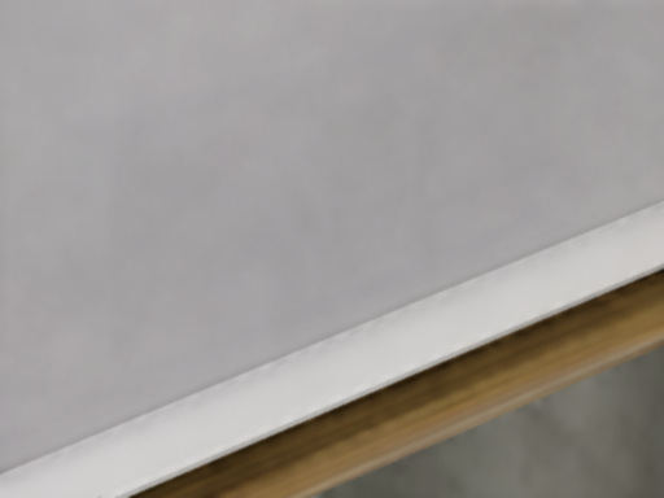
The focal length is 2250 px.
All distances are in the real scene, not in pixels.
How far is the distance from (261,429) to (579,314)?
0.097 meters

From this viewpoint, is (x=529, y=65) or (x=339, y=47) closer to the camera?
(x=339, y=47)

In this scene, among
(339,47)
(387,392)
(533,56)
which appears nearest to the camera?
(339,47)

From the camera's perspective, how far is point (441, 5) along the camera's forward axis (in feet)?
1.522

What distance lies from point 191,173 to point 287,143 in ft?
0.074

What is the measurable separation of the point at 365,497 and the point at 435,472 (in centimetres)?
8.3

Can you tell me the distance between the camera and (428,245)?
19.97 inches

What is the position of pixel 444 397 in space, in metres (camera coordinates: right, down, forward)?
(0.027, 0.035, 0.535)

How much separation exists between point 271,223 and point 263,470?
0.069 m

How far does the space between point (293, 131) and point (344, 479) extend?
0.107 metres

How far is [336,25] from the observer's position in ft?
1.478

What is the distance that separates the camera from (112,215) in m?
0.447

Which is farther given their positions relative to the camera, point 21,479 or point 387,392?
point 387,392

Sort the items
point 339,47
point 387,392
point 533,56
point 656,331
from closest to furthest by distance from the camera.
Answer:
1. point 339,47
2. point 533,56
3. point 387,392
4. point 656,331

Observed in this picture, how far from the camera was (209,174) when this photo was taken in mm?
456

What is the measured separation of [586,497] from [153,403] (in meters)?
0.397

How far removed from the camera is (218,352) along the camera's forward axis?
48.9 centimetres

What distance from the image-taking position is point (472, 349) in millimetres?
533

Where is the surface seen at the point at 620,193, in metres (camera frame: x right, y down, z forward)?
(0.069, -0.013, 0.535)

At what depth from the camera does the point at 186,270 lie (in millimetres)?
468

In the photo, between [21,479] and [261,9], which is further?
[21,479]

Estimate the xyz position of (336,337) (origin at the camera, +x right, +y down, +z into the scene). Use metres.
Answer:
(0.001, 0.020, 0.508)

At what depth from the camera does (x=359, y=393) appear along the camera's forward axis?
0.498m
